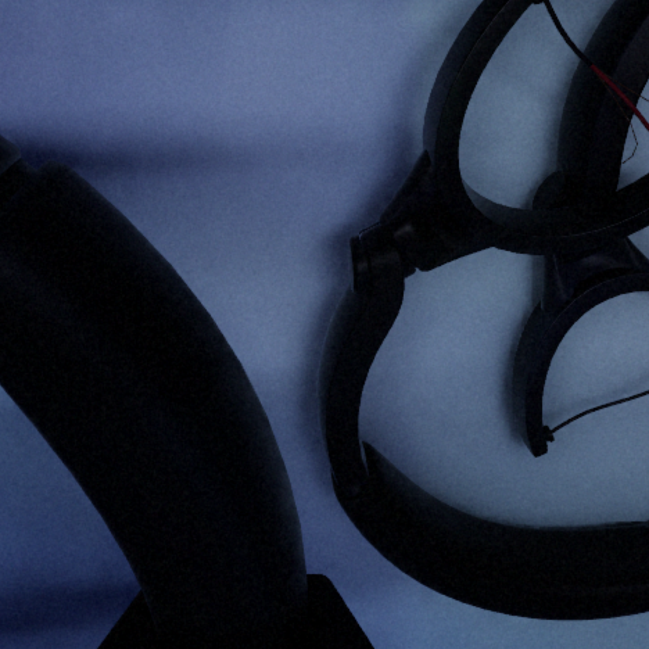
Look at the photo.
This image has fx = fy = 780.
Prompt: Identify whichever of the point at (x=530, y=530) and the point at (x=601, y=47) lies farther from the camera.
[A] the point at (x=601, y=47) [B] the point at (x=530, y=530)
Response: B

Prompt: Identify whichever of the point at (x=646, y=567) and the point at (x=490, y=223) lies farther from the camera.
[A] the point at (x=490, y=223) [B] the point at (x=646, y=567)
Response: B

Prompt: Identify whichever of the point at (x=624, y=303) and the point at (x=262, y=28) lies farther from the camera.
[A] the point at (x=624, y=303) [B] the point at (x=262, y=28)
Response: A

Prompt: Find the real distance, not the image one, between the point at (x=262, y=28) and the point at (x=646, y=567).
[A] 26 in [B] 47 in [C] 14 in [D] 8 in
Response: D

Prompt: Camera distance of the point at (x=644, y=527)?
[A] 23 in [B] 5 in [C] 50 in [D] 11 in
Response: D

